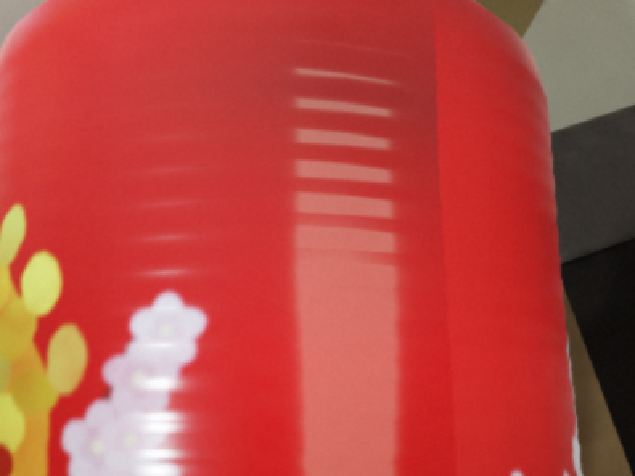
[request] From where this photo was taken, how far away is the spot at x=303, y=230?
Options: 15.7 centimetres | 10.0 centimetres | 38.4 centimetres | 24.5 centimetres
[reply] 10.0 centimetres
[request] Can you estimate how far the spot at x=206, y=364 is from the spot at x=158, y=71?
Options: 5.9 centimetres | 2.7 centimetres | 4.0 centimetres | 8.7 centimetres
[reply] 4.0 centimetres
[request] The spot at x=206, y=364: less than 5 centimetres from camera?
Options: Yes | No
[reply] No
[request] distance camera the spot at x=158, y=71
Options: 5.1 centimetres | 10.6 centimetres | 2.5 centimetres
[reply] 10.6 centimetres
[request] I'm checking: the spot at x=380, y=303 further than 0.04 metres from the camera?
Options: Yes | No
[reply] Yes
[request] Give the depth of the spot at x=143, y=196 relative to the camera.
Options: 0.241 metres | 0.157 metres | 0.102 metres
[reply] 0.102 metres
